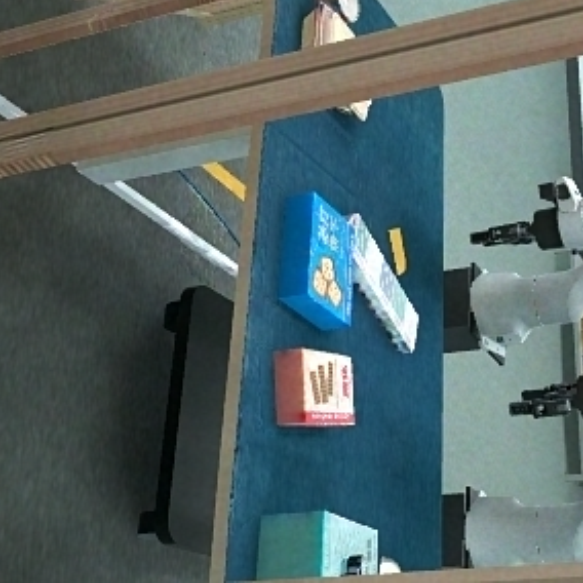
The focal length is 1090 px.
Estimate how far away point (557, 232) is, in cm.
194.7
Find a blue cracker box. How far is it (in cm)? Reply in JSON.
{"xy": [331, 278], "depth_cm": 167.1}
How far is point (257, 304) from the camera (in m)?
1.558
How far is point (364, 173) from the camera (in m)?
1.979
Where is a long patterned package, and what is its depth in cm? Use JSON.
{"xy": [399, 315], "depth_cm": 193.3}
